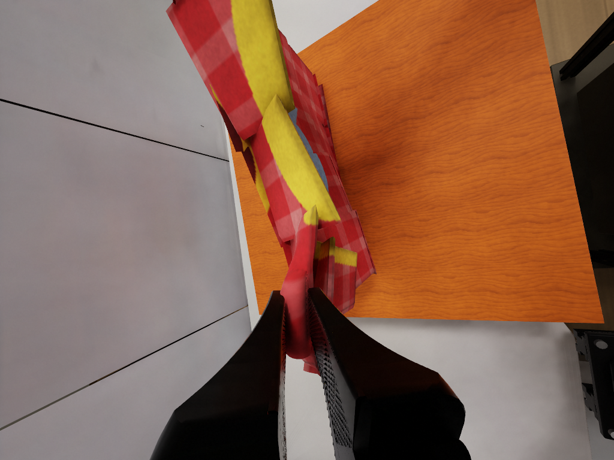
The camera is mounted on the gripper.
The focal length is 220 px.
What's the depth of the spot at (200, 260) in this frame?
50.4 cm
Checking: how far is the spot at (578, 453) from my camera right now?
31.1 cm
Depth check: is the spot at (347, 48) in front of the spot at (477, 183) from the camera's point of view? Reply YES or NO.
NO
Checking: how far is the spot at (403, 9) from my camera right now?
30.0 cm
